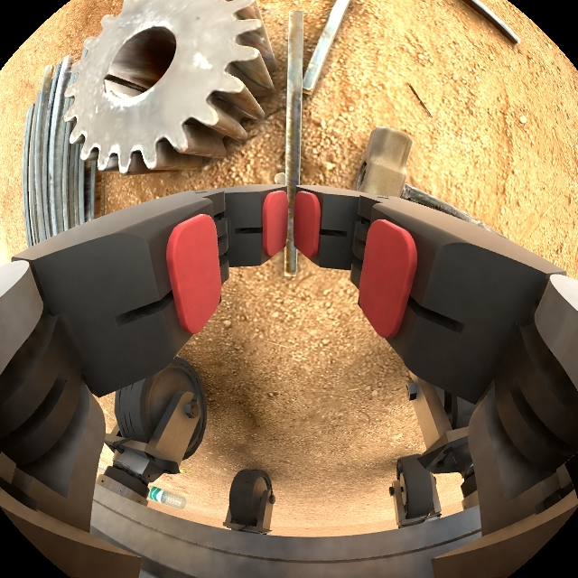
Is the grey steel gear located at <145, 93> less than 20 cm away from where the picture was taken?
Yes

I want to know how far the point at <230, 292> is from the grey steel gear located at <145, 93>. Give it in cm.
Roughly 20.5 cm

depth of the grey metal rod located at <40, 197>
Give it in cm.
Roughly 19.1 cm

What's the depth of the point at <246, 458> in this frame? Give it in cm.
Roughly 42.2 cm

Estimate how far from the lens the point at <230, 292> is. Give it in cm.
Roughly 26.2 cm

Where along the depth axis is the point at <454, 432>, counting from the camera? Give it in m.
Roughly 0.128 m

